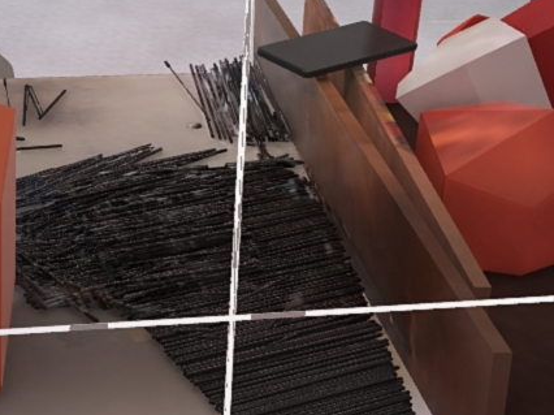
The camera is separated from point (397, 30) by 1.7 meters.
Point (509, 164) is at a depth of 1.4 meters.
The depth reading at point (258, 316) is 0.9 meters.
